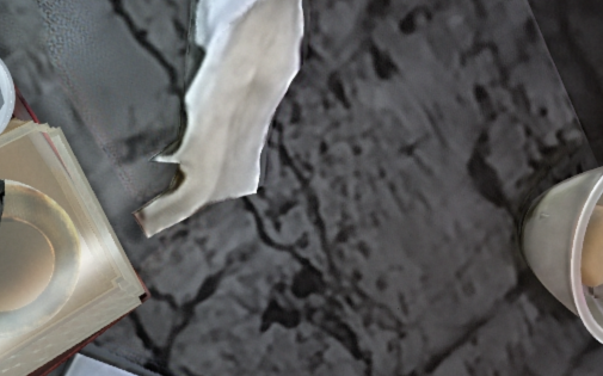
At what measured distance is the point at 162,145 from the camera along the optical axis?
0.34 meters

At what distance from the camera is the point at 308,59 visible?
37.5cm

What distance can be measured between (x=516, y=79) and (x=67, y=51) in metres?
0.26

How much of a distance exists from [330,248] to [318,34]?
108mm

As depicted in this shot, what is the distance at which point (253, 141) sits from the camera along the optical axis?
0.35 m

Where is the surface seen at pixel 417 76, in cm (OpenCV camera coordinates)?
(6.1, -5.9, 41.0)

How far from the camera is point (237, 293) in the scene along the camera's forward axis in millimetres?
369

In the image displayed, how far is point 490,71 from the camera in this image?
17.18 inches

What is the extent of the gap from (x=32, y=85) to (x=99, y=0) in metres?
0.04

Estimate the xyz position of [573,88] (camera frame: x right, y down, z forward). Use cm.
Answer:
(16.1, -5.9, 46.2)

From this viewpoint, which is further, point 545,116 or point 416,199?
point 545,116

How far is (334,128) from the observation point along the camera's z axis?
38.7cm

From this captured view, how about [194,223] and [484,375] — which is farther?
[484,375]

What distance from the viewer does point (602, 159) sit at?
0.48 m

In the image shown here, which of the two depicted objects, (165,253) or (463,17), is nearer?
(165,253)

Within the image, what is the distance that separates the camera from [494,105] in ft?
1.45

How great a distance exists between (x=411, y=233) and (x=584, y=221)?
0.288 ft
